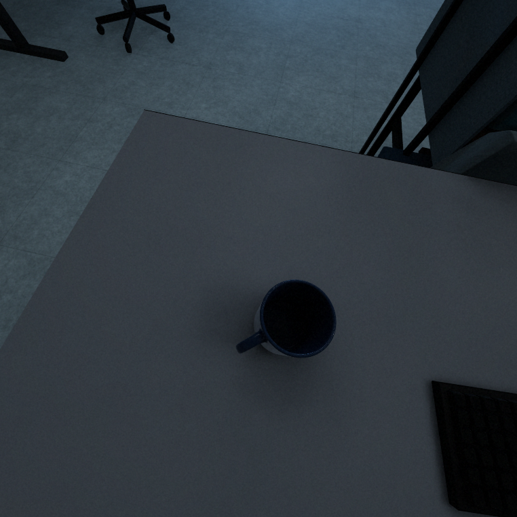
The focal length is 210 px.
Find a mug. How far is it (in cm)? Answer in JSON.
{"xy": [300, 326], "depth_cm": 29.8}
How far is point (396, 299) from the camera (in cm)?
32.6
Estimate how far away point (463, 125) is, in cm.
56.0
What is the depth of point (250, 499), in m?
0.235
